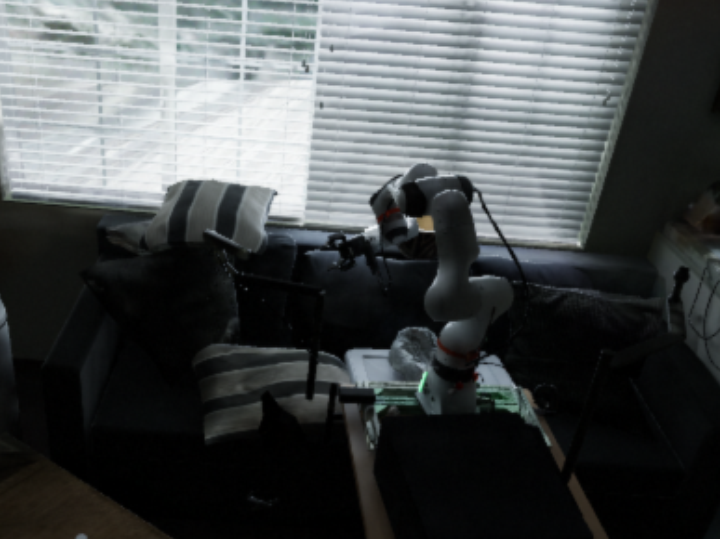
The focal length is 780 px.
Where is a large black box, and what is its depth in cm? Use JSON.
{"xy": [467, 512], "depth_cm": 168.1}
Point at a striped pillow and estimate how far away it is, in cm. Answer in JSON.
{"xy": [205, 201], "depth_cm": 276.7}
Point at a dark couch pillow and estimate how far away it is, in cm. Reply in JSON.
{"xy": [173, 302], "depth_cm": 271.2}
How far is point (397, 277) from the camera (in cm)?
293.4
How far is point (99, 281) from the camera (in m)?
2.737
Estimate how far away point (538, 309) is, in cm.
282.2
